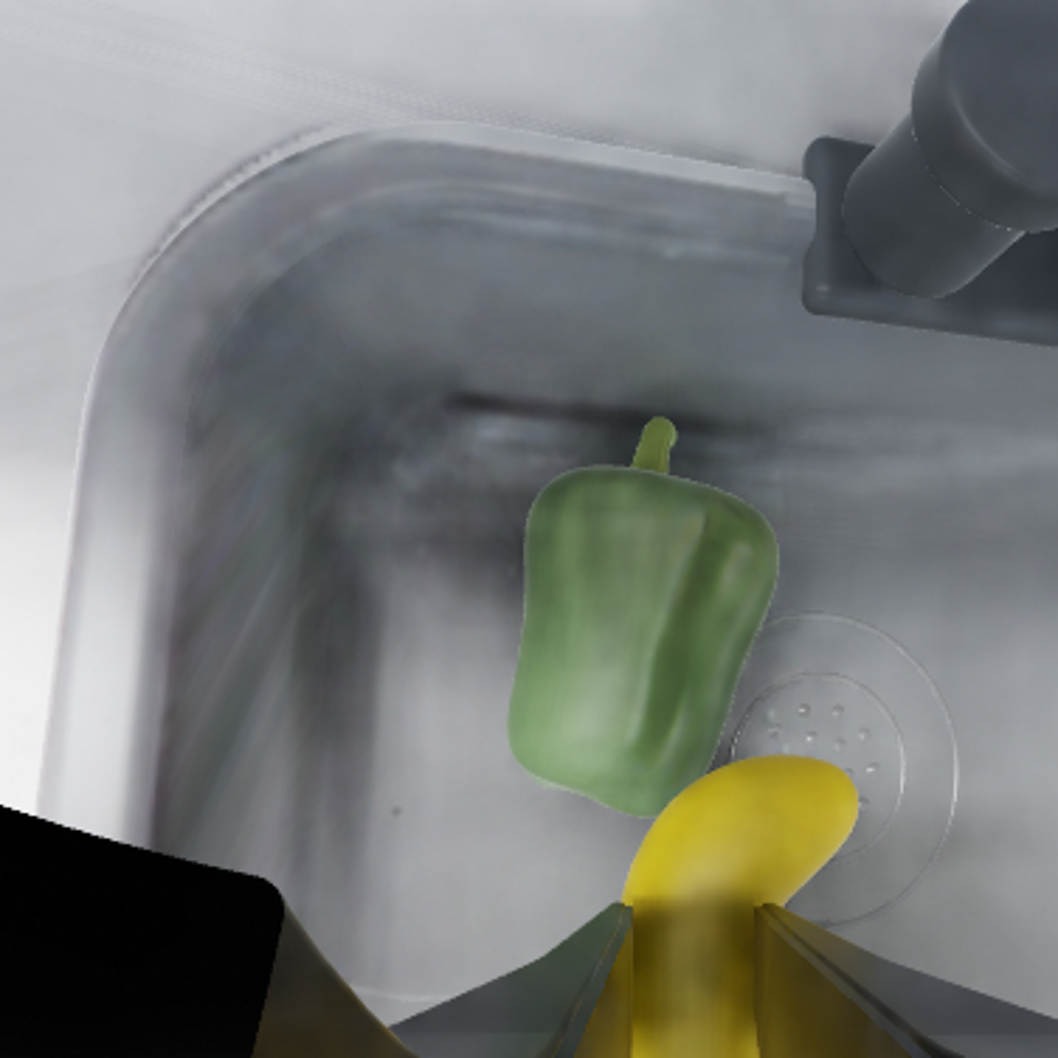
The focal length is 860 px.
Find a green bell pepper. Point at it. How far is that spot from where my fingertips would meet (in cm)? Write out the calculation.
Where the fingertips would meet: at (686, 931), depth ≈ 11.1 cm
Green bell pepper: at (609, 626), depth ≈ 13.5 cm
Ahead = object depth - fingertip depth = 13.5 - 11.1 = 2.4 cm
Right of the fingertips ≈ -1.1 cm
Down from the fingertips ≈ -3.8 cm
Distance = √(ahead² + right² + down²) = √(2.4² + (-1.1)² + (-3.8)²) = 4.6 cm
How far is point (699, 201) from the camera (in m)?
0.124
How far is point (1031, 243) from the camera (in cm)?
13.4
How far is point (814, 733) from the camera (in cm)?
18.3
